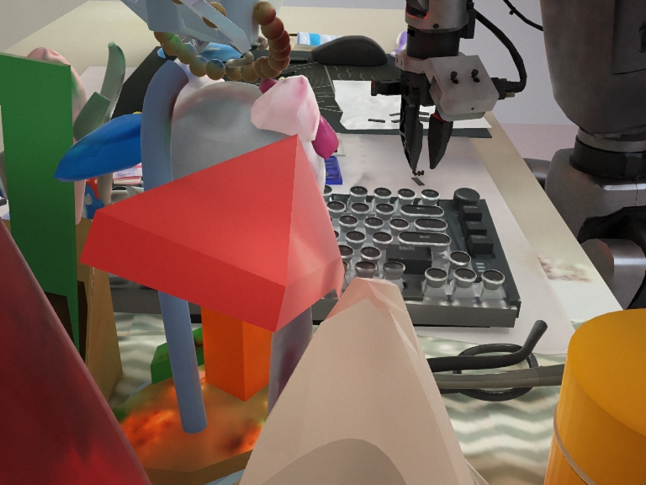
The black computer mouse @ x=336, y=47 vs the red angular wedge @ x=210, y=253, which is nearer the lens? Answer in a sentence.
The red angular wedge is nearer.
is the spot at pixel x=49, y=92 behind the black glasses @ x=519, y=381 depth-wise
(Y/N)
N
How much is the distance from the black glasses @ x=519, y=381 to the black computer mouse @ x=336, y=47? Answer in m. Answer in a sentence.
I get 0.811 m.
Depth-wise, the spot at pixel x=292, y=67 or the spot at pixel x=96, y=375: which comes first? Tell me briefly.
The spot at pixel x=96, y=375, it seems.
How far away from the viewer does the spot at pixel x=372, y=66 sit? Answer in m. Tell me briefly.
Roughly 1.136 m.
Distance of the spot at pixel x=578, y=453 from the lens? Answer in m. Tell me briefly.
0.295 m, roughly.
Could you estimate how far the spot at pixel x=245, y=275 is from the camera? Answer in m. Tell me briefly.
0.200 m.
